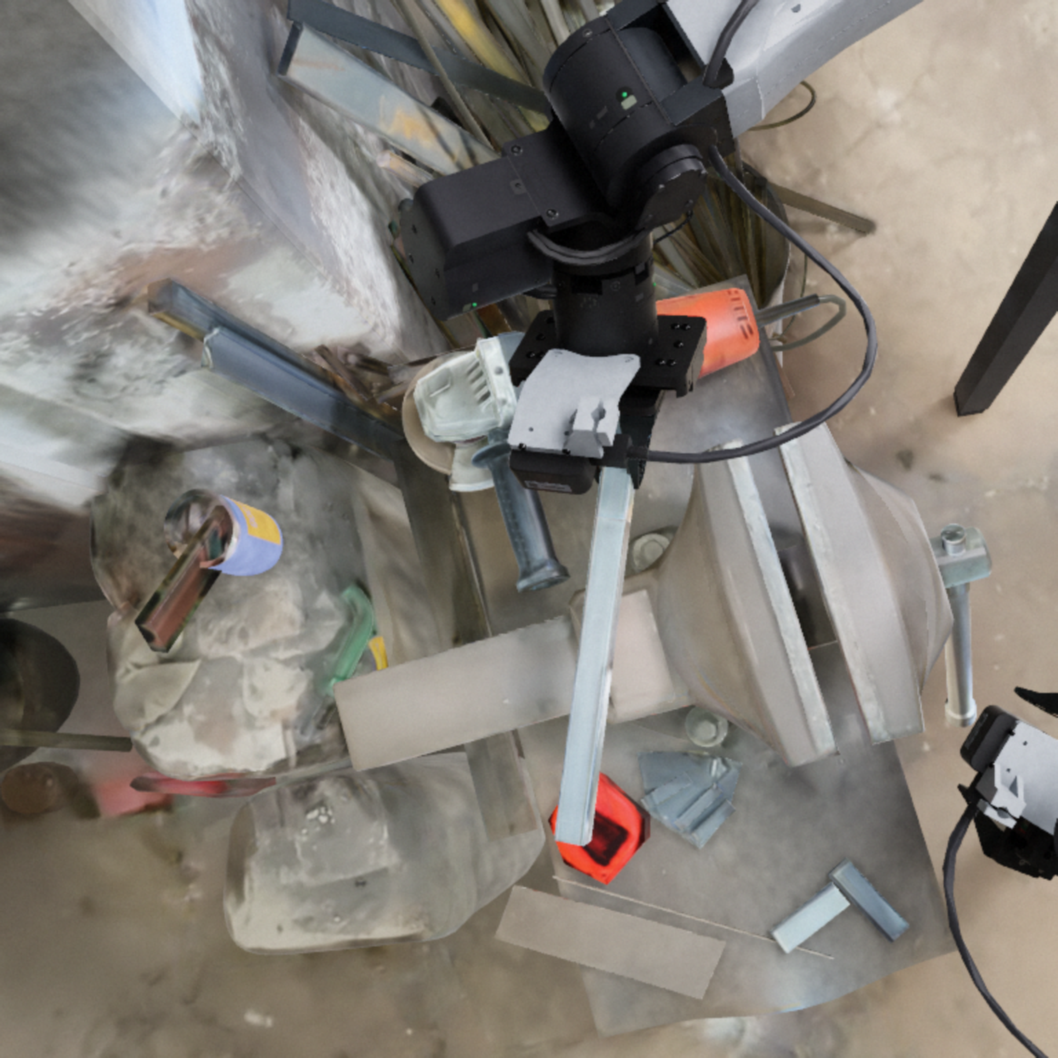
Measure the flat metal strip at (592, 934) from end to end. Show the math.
Actual span ≈ 16.4 cm
Endpoints: (504, 909), (713, 970)
Span in pixels = √((713 - 504)² + (970 - 909)²) = 218 px
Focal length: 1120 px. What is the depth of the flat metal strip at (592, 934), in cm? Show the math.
Depth = focal length · actual span / span in pixels = 1120 · 16.4 / 218 = 84.3 cm
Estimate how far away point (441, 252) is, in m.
0.52
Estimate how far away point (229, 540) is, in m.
1.09
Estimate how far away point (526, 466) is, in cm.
58.6
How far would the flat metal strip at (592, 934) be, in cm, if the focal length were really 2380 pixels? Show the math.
Depth = focal length · actual span / span in pixels = 2380 · 16.4 / 218 = 179.0 cm
